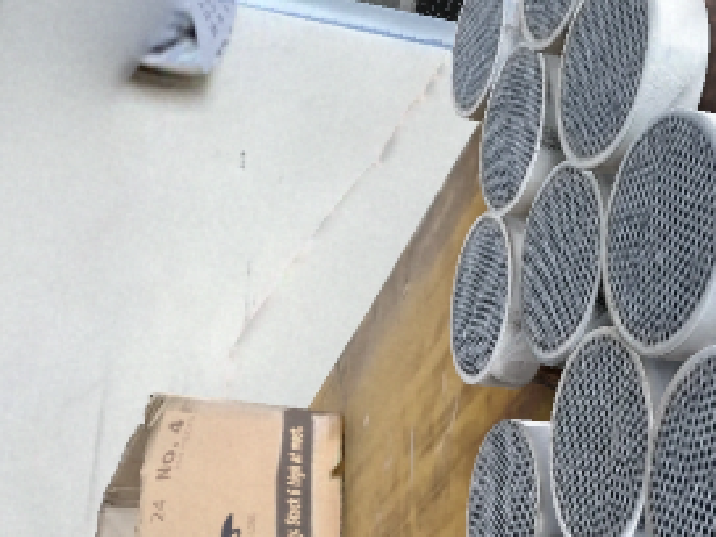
Looking at this photo, would you say the surface at (377, 325) is nearer to the camera than the surface at (490, 38)? (yes/no)
Answer:
No.
Which is closer to where the photo was taken from, the surface at (204, 438) or the surface at (119, 493)?
Answer:
Of the surface at (204, 438) and the surface at (119, 493), the camera is closer to the surface at (204, 438).
Find the distance between the surface at (527, 175) and the camera. Measure in cm.
Answer:
The surface at (527, 175) is at a depth of 47.9 centimeters.
How much is the distance from the surface at (204, 438) to the surface at (119, 493), in cm?
Answer:
Taking depth into account, the surface at (204, 438) and the surface at (119, 493) are 25.2 centimeters apart.
If I'm looking through this camera, how far away is the surface at (698, 430), in cm?
Answer:
The camera is separated from the surface at (698, 430) by 31.7 centimeters.
Work out how far the surface at (477, 88) is from the camera's viewpoint. Measure in cm.
Answer:
The range from the camera to the surface at (477, 88) is 56.1 centimeters.
